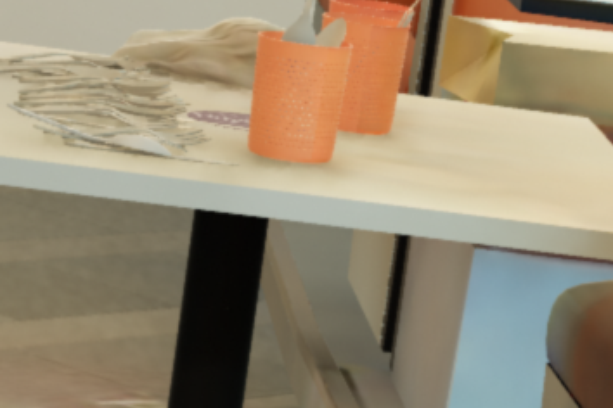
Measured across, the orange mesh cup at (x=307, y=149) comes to 0.08 meters.
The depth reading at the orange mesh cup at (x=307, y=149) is 3.15 meters.
